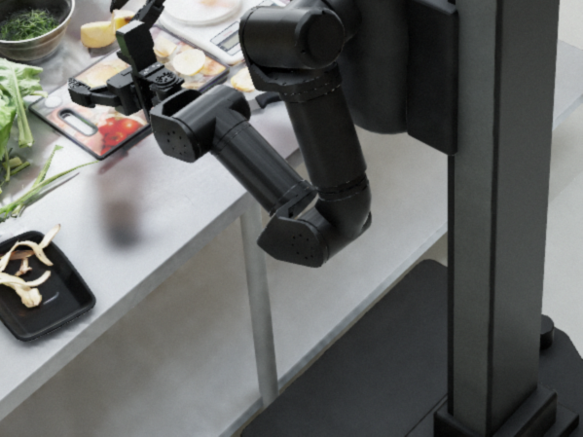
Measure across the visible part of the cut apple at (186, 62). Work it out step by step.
Physical span ≈ 5.8 cm
Edges: (173, 62), (205, 62)
Apparent span = 205 - 173 = 32 px
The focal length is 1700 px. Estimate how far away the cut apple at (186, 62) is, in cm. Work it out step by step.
Distance = focal length * physical span / apparent span = 1700 * 5.8 / 32 = 308.1 cm
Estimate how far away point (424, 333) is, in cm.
327.3
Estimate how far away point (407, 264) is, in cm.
353.6
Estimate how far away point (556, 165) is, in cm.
397.2
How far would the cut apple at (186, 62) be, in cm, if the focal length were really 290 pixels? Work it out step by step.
Distance = focal length * physical span / apparent span = 290 * 5.8 / 32 = 52.6 cm
